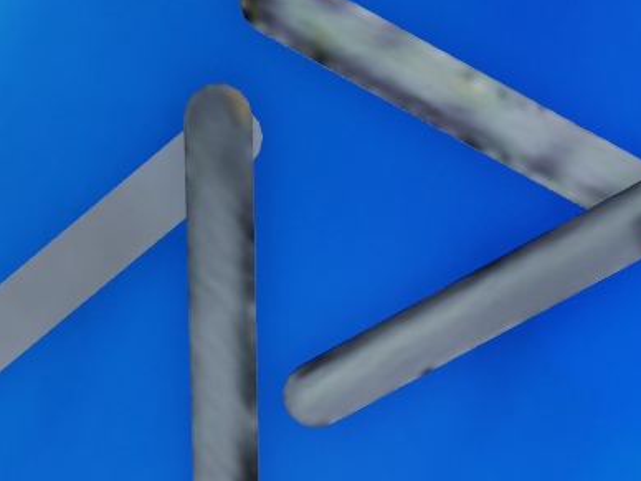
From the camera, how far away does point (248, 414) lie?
0.195 meters

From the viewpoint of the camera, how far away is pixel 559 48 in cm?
19.3

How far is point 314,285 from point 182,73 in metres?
0.048

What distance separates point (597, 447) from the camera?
0.200 m

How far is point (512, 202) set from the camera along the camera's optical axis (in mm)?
196

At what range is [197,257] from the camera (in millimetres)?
191

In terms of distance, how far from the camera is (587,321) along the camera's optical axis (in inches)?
7.80

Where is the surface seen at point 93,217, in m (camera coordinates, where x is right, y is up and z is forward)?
(-0.044, 0.004, 0.192)

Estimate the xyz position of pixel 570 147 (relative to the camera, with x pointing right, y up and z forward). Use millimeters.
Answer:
(48, 18, 192)

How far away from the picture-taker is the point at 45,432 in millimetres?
199

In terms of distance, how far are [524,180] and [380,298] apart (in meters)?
0.036

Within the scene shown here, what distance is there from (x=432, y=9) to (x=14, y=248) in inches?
3.69

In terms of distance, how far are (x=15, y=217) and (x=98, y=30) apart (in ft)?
0.131

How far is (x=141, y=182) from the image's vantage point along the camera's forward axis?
0.628 ft
